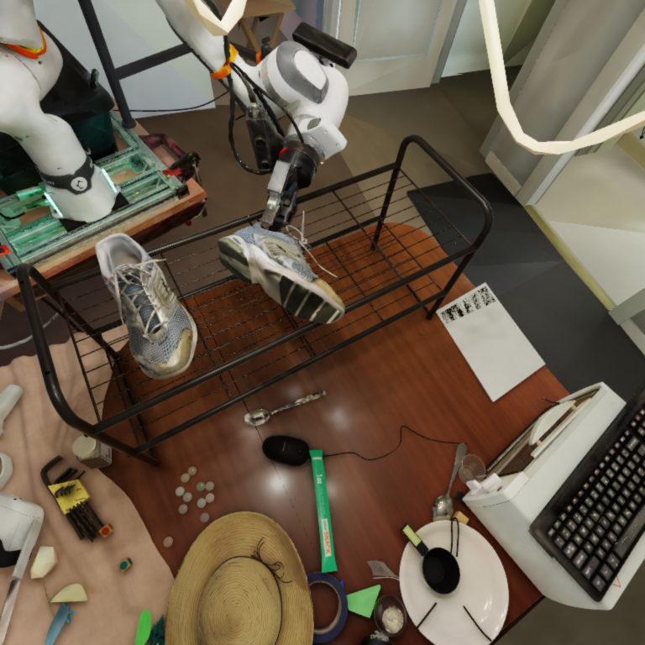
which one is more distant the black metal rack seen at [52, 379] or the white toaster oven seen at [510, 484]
white toaster oven
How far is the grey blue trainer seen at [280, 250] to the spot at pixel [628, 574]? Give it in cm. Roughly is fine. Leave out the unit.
80
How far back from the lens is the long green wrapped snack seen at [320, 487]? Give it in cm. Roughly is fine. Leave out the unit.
81
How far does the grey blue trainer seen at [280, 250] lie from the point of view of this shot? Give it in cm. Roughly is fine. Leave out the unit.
65
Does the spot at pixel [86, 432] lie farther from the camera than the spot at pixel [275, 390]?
Nope
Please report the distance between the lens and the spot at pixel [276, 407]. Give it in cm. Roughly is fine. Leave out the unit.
92
